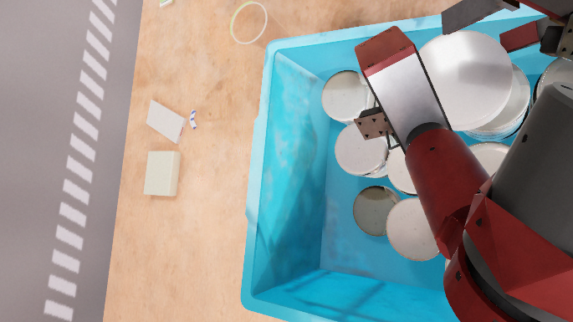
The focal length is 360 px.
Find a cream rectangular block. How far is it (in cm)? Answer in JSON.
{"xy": [163, 161], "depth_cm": 96.1}
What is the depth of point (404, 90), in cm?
26.8
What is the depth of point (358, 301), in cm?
55.5
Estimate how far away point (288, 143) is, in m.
0.633
